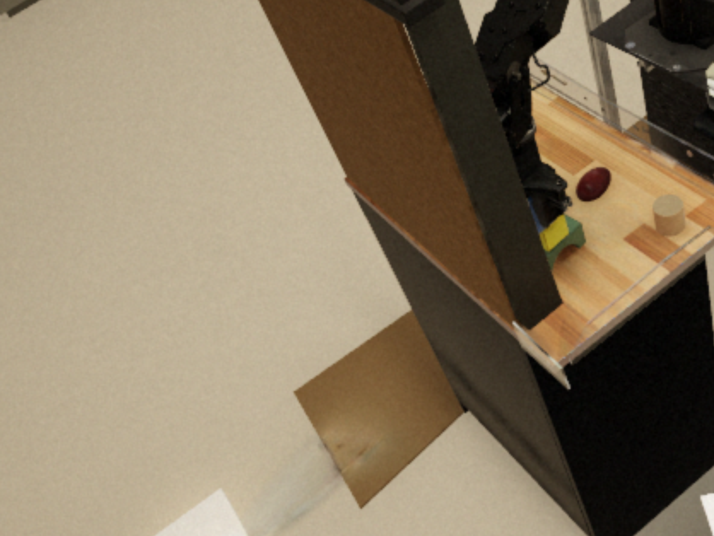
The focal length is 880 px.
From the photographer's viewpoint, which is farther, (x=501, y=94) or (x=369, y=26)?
(x=501, y=94)

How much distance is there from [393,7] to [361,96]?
212 millimetres

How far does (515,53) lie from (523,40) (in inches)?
0.57

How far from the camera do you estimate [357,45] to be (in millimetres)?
703

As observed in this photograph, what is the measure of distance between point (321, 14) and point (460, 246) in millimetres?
240

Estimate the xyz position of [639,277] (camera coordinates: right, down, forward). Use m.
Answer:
(0.269, 0.009, 0.817)

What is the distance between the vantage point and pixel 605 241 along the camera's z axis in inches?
33.87

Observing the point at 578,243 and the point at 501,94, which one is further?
the point at 578,243

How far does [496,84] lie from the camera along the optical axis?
698mm

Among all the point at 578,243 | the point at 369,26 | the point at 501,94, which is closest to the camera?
the point at 369,26

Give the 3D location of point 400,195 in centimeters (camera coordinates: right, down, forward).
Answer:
(4.5, -7.3, 89.1)

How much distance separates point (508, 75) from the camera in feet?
2.259

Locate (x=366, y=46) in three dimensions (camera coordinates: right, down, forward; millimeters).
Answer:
(8, -171, 686)

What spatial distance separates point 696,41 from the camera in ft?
3.140

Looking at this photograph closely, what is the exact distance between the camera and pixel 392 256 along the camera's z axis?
1.132m

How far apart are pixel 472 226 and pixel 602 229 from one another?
19.9 centimetres

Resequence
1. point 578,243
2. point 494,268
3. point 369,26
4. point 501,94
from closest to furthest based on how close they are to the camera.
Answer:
1. point 369,26
2. point 501,94
3. point 494,268
4. point 578,243

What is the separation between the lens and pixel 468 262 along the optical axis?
822 millimetres

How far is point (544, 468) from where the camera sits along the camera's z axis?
1147 millimetres

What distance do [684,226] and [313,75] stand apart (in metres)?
0.396

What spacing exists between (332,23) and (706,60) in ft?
1.506

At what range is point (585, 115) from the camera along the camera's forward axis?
991mm
